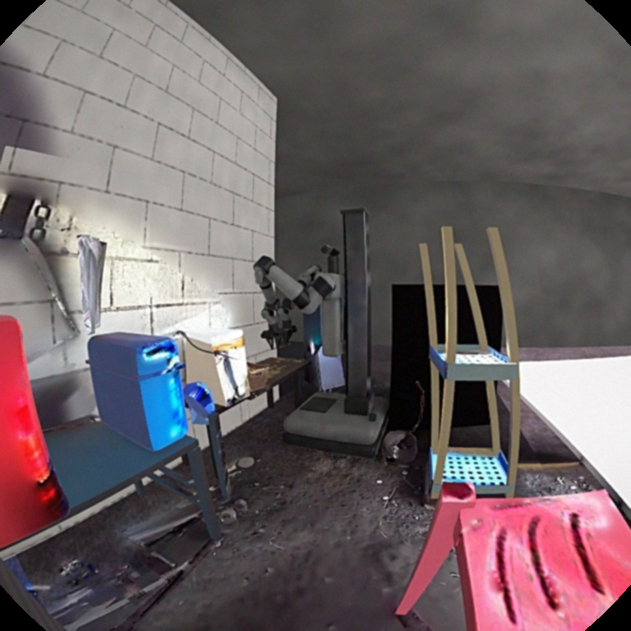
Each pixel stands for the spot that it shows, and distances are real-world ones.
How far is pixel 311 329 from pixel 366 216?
1105 mm

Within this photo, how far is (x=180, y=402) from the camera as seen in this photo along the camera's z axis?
0.694 metres

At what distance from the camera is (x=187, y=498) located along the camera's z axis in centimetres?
74.0

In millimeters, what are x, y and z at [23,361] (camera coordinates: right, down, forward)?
(-471, 74, 284)

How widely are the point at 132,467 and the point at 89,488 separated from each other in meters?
0.133

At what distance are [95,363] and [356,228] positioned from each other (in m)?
1.216

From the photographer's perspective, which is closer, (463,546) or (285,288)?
(463,546)

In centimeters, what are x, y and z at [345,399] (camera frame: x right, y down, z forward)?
(15.1, 42.5, 139.4)

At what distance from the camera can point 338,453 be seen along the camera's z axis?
1.252 meters

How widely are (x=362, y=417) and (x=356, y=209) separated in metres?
1.025

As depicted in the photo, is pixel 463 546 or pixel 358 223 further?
pixel 358 223

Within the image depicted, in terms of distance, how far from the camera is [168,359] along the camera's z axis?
2.170 ft

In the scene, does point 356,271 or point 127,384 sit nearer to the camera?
point 127,384

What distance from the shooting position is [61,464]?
17.74 inches

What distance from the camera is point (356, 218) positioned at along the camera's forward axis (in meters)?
1.324

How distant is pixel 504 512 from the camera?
1.049 feet

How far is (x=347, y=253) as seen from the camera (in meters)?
1.359
